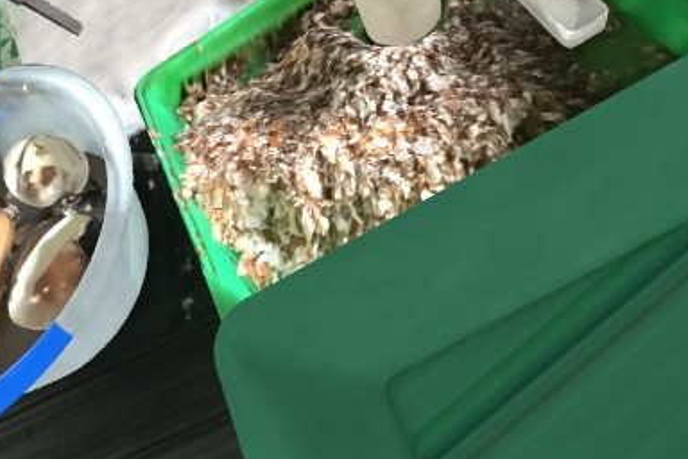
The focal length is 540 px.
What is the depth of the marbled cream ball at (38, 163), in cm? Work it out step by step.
True span ≈ 7.2 cm
Opposite edges: (38, 134), (38, 199)
Span in pixels = 199 − 134 = 65 px
Distance from the camera = focal length × true span / span in pixels = 540 × 7.2 / 65 = 59.8 cm
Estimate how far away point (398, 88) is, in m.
0.561
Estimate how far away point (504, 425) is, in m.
0.457
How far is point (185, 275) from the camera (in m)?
0.608
